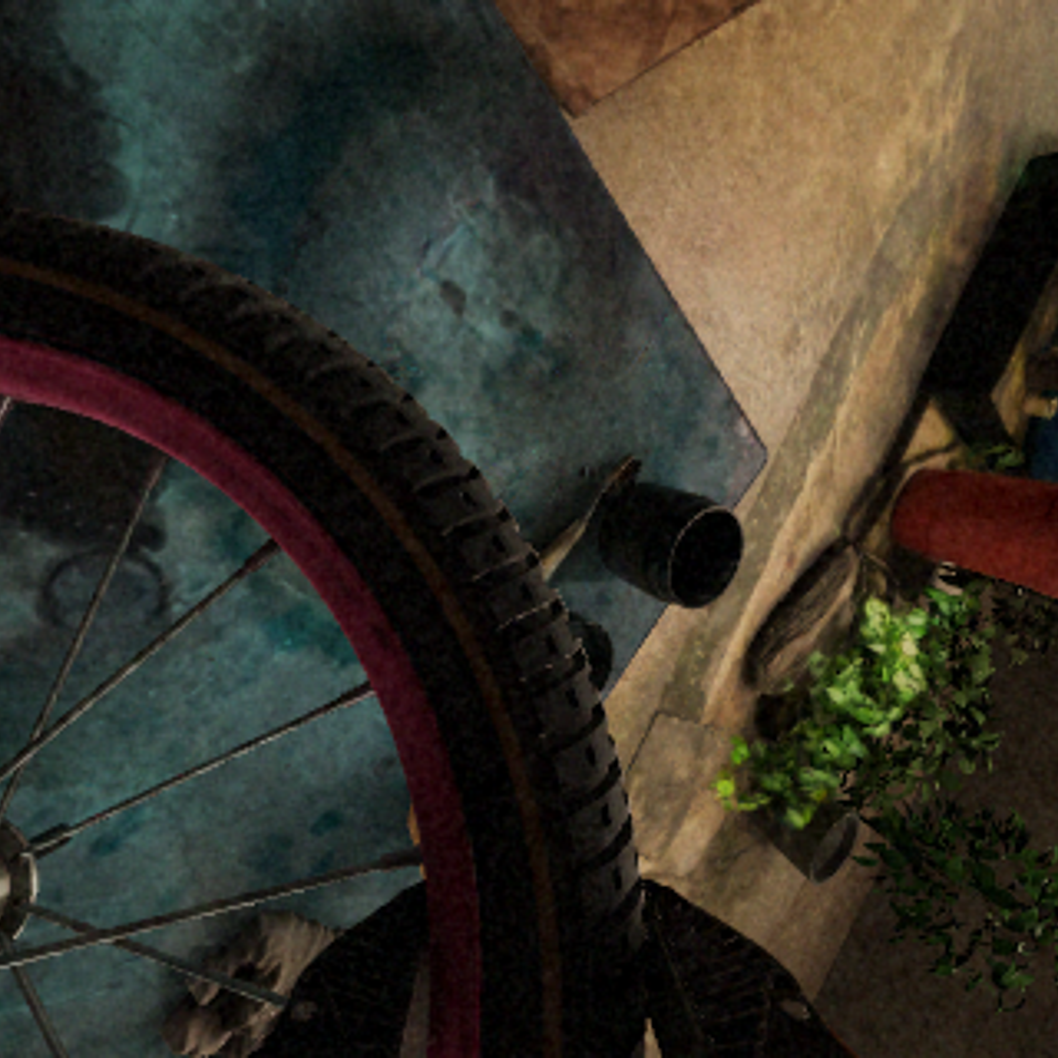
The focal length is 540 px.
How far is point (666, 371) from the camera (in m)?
0.438
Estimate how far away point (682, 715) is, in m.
1.796
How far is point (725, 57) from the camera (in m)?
1.231
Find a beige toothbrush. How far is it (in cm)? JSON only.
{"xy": [553, 557], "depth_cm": 41.7}
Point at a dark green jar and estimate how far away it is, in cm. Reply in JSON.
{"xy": [692, 530], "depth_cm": 45.2}
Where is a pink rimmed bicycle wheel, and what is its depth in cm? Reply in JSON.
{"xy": [500, 702], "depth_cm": 12.3}
